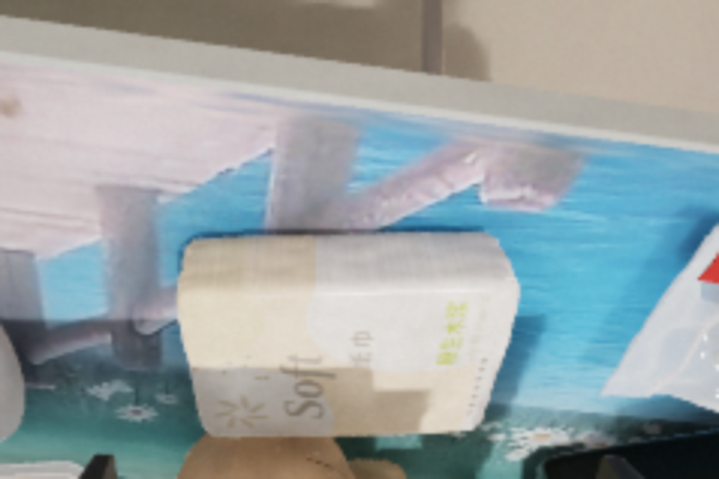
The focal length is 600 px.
| the soft tissue pack at (437, 326) aperture needed | 64mm |
| the soft tissue pack at (437, 326) camera range | 115mm |
